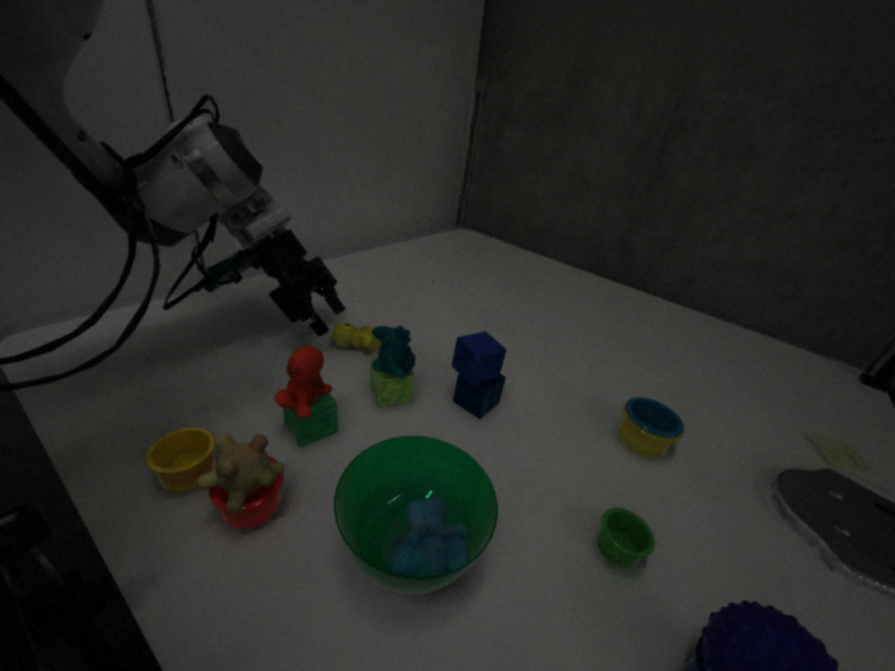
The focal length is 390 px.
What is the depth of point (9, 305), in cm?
59.2
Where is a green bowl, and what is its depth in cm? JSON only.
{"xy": [379, 474], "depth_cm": 42.6}
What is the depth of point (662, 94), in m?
0.96
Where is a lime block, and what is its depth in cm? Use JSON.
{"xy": [392, 387], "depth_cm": 56.5}
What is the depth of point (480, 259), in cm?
118.8
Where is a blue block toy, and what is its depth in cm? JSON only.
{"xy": [478, 352], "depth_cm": 54.6}
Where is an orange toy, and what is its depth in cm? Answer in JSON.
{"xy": [297, 396], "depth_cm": 46.6}
